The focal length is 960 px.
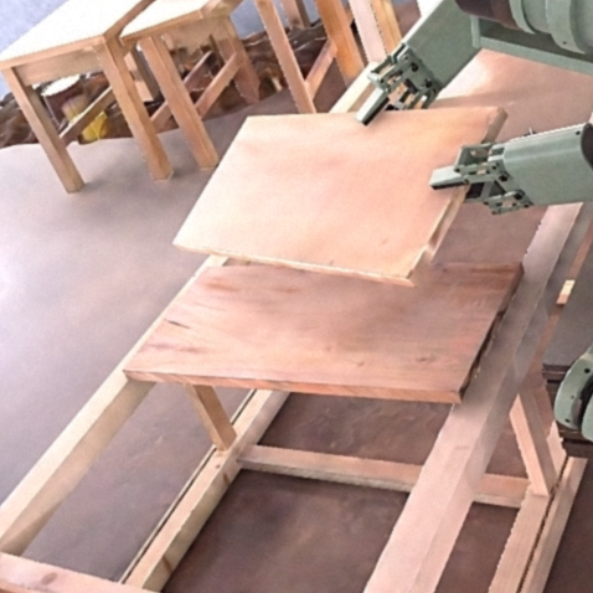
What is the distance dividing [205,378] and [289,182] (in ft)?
1.024

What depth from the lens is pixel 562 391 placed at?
819 millimetres

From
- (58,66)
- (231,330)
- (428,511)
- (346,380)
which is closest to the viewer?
(428,511)

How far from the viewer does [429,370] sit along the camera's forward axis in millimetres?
1144

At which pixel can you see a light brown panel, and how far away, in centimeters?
[359, 179], 128.6 centimeters

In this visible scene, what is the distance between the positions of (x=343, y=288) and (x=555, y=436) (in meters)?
0.366

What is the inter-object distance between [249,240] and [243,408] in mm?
417

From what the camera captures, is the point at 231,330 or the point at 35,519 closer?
the point at 35,519

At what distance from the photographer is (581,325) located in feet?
3.417

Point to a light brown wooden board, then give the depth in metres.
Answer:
(276, 349), 1.287 metres

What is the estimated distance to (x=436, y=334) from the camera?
119.7cm

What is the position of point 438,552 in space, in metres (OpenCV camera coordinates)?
(0.142, 0.257, 0.976)

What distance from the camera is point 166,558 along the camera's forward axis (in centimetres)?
145.9

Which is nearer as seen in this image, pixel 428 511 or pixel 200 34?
pixel 428 511

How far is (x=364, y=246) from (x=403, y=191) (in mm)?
85

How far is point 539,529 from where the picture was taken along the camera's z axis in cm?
126.4

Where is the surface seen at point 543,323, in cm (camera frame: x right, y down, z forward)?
(31.0, 3.4, 123.1)

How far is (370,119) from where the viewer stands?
134.0cm

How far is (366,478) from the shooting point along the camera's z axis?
4.815 ft
